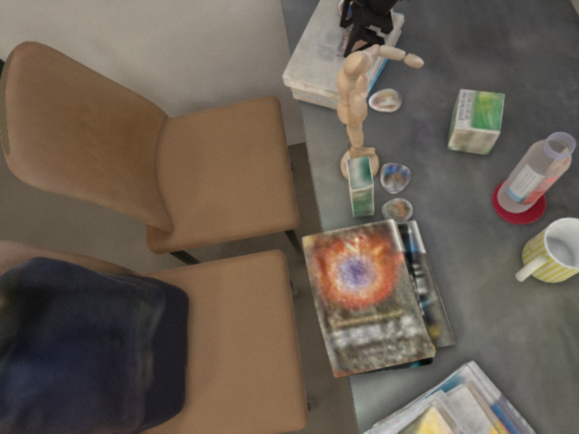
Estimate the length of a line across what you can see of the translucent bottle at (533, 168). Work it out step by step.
Real size ≈ 5.8 cm
Endpoints: (522, 157), (551, 185)
Apparent size = √((551 - 522)² + (185 - 157)²) = 40 px
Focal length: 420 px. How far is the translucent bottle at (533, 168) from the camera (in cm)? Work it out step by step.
Depth = focal length × real size / apparent size = 420 × 5.8 / 40 = 60.9 cm
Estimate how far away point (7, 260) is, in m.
0.78
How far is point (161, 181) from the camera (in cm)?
123.7
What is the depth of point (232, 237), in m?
1.16
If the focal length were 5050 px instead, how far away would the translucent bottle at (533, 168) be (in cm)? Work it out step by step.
Depth = focal length × real size / apparent size = 5050 × 5.8 / 40 = 732.2 cm
